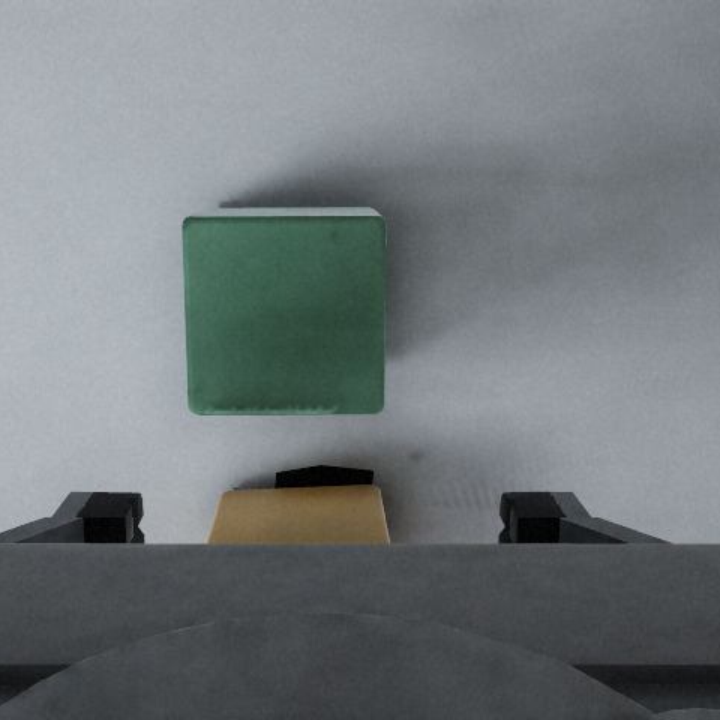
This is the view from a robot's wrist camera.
Give the depth of the green block at pixel (309, 273) relative to the camera. Answer in a sentence.

The depth is 21.6 centimeters.

I'm about to grab the green block at pixel (309, 273). How wide is it? Answer in a sentence.

My estimate is 4.7 centimeters.

